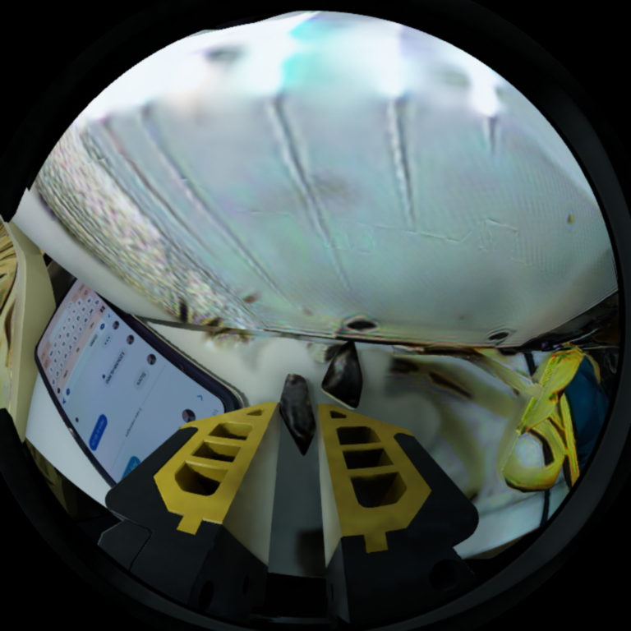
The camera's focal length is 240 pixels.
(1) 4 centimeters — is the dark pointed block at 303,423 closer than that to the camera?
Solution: No.
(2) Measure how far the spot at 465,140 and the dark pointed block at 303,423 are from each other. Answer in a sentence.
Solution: The segment joining the spot at 465,140 and the dark pointed block at 303,423 has a length of 9.6 centimeters.
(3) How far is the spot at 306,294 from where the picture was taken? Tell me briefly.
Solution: The spot at 306,294 sits 6.7 centimeters from the camera.
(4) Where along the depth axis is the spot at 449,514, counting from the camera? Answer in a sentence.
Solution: The range from the camera to the spot at 449,514 is 2.8 centimeters.
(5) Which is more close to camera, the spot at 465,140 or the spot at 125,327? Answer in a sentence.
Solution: Depth-wise, of the spot at 465,140 and the spot at 125,327, the nearer is the spot at 465,140.
